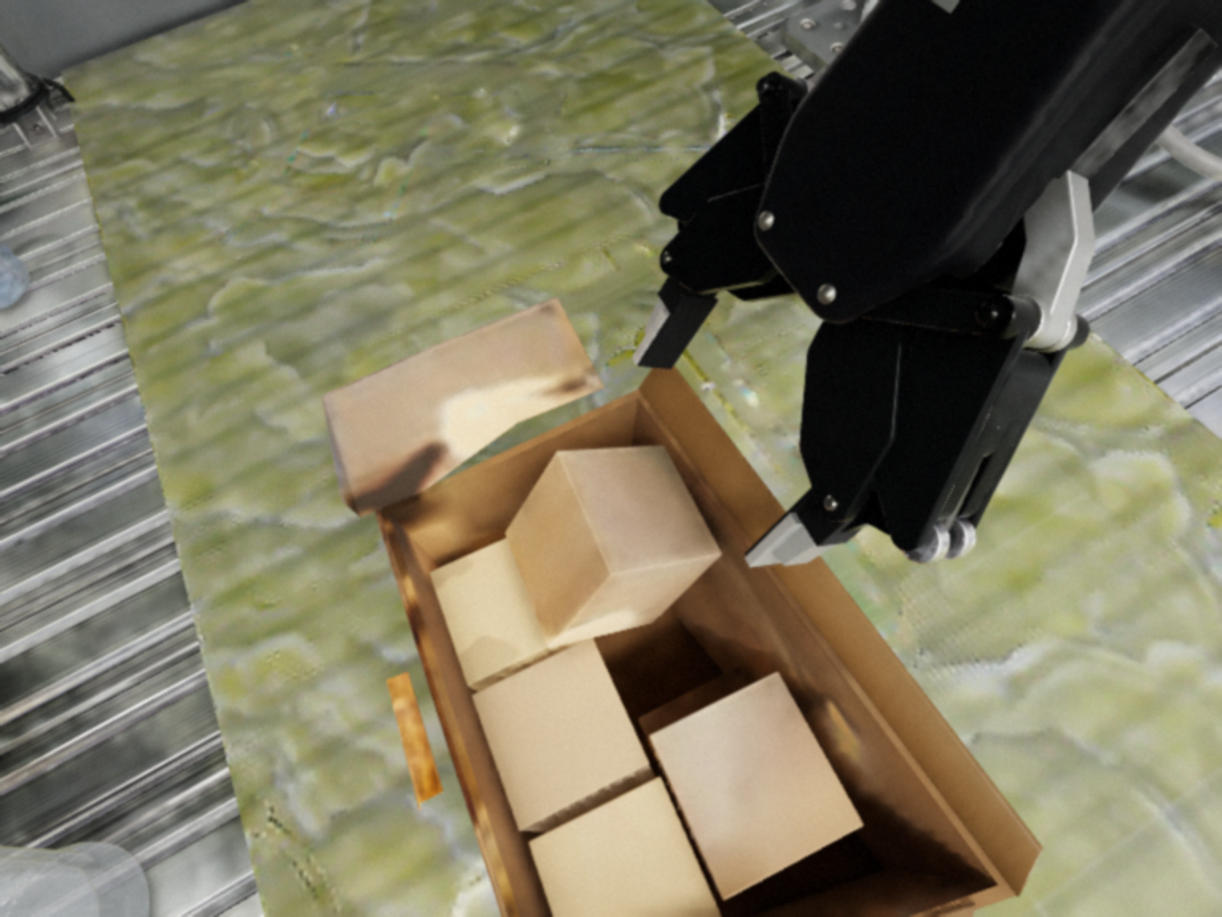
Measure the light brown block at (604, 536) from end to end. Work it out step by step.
Real span ≈ 8.1 cm
Edge pixels: (518, 569), (694, 503)
Apparent span = √((694 − 518)² + (569 − 503)²) = 188 px
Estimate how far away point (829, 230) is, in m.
0.182
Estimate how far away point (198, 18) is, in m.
0.791
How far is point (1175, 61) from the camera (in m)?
0.140
